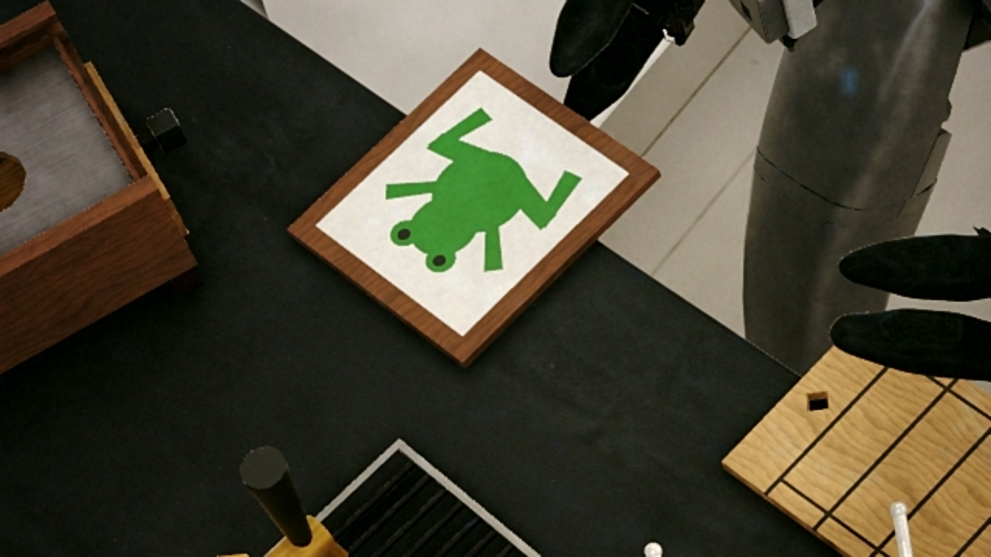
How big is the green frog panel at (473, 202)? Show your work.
True size ≈ 14.3 cm
Opposite edges: (374, 300), (570, 108)
Size in pixels = √((570 - 374)² + (300 - 108)²) = 274 px
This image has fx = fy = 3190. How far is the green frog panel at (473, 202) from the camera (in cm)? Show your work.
Distance from the camera = focal length × true size / size in pixels = 3190 × 14.3 / 274 = 166.5 cm
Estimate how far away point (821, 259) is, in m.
1.813
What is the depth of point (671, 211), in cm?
250.3
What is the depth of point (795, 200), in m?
1.803
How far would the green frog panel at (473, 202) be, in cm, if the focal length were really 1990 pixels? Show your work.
Distance from the camera = focal length × true size / size in pixels = 1990 × 14.3 / 274 = 103.9 cm
